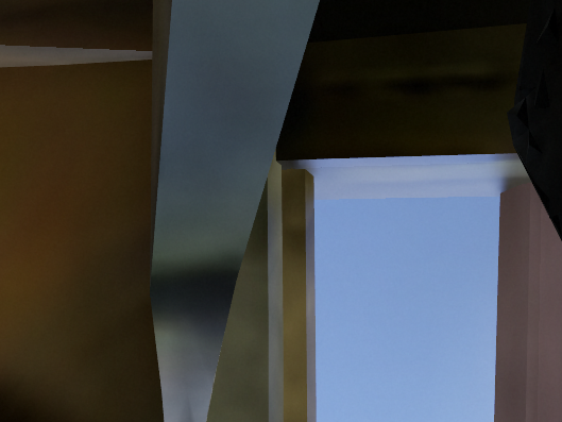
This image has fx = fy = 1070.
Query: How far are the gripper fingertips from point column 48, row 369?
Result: 15.5 centimeters.
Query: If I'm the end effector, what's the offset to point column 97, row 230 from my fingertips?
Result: I'd say 2.9 centimeters to the left, 10.2 centimeters down and 12.7 centimeters forward.
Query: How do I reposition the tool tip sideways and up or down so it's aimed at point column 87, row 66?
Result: 3.5 centimeters to the left and 7.9 centimeters down.
